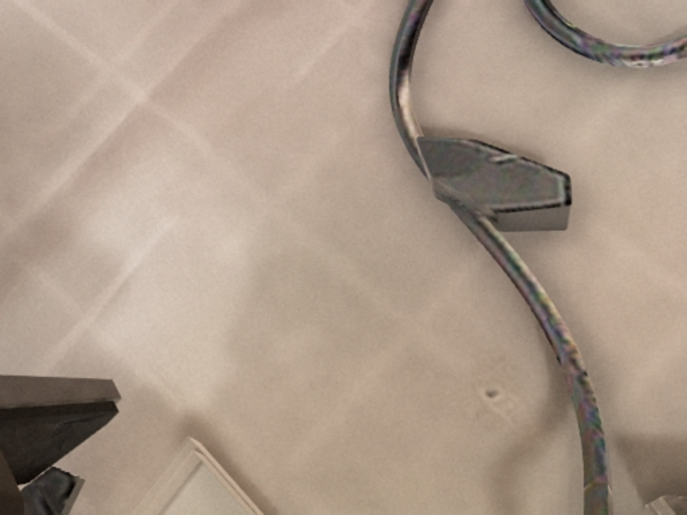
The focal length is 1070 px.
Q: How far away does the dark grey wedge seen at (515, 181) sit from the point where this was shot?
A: 23 cm.
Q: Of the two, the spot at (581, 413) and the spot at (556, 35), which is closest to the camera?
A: The nearer one is the spot at (581, 413).
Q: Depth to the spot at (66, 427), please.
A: That's 17 cm.
